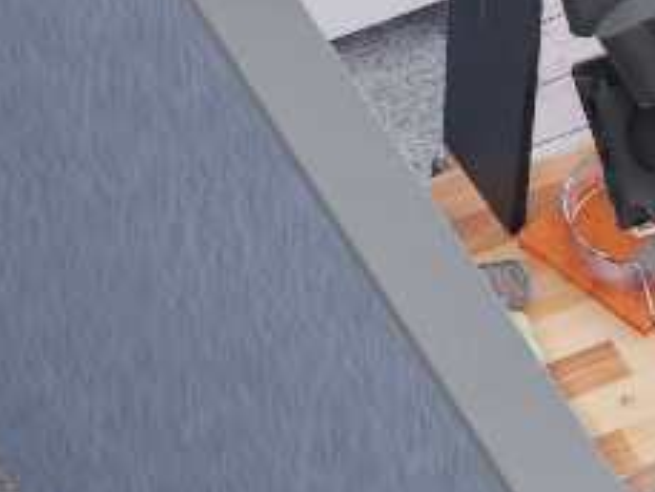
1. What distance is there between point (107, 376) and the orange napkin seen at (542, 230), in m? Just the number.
0.41
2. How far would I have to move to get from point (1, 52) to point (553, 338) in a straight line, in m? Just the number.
0.49
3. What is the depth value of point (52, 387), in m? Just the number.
4.69
